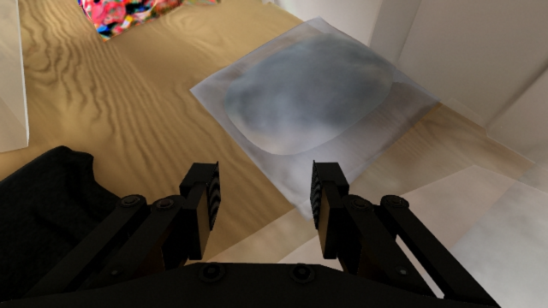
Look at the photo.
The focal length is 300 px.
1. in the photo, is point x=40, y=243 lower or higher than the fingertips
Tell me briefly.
Point x=40, y=243 is lower in the photo.
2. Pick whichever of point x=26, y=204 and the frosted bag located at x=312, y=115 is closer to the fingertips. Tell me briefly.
Looks like the frosted bag located at x=312, y=115.
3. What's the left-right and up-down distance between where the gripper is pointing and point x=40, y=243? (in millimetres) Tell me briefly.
Approximately 210 millimetres left and 134 millimetres down.
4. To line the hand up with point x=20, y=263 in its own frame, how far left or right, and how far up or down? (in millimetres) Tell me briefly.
The gripper should go 221 millimetres left and 143 millimetres down.
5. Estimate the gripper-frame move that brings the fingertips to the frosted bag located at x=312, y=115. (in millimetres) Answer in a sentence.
Move the gripper 43 millimetres right, 40 millimetres down and 203 millimetres forward.
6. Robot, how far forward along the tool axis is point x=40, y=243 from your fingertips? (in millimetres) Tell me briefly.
Still 115 millimetres.
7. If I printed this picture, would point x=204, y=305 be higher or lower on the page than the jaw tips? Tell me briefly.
Point x=204, y=305 is lower in the picture.
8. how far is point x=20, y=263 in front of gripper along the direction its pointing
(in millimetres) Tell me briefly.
101 millimetres forward.
